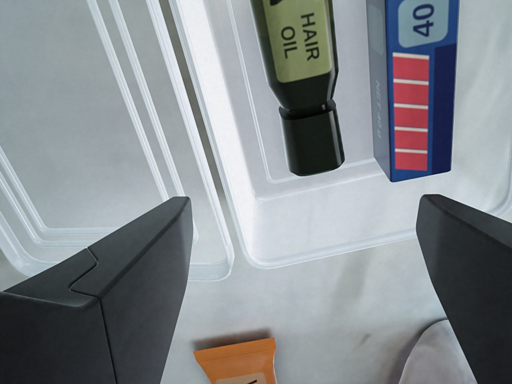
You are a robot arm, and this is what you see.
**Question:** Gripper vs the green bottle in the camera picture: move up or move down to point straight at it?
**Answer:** Up.

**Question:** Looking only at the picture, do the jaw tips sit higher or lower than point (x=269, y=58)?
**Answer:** Lower.

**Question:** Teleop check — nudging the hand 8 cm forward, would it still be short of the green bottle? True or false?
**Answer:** False.

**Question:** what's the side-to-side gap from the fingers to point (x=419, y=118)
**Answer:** Right: 4.6 cm.

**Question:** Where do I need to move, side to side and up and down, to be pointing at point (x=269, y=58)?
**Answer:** Left: 0.8 cm; up: 2.7 cm.

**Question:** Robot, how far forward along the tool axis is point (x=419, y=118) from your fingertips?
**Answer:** 6.3 cm.

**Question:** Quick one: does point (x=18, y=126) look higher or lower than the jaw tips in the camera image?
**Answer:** Higher.

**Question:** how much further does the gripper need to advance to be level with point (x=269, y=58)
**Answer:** 6.0 cm.

